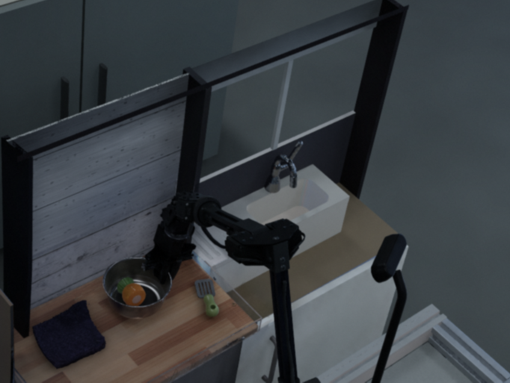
Could you tell me the width of the purple cloth? A rough figure will do.
=> 0.1 metres
